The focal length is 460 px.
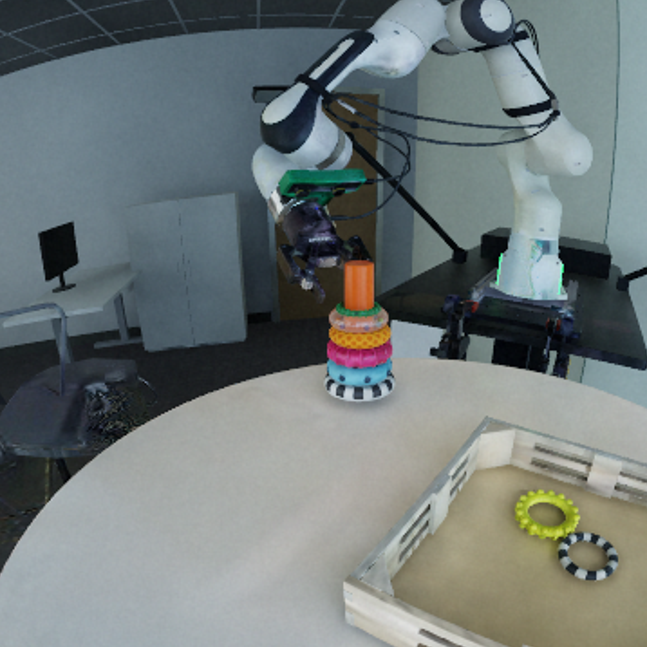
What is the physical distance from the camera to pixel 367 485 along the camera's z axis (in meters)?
0.470

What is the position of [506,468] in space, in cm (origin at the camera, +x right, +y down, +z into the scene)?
(20.7, 16.3, 46.9)

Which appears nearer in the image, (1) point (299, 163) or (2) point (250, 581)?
(2) point (250, 581)

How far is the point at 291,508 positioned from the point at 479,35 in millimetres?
808

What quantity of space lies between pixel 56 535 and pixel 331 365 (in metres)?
0.429

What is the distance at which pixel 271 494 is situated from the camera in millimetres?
464

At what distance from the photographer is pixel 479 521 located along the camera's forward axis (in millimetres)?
394

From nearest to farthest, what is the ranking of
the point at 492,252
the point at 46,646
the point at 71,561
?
the point at 46,646 < the point at 71,561 < the point at 492,252

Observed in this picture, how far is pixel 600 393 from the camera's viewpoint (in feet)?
2.073

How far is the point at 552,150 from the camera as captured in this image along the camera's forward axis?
0.794m

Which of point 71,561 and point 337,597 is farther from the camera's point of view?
point 71,561

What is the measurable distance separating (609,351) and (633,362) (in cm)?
5.2

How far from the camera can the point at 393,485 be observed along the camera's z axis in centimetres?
46.7

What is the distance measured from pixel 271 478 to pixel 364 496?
0.109 metres

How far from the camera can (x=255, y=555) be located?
0.380 meters

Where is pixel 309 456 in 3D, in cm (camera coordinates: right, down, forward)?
(-1.8, 15.7, 52.8)

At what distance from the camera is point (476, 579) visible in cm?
32.7
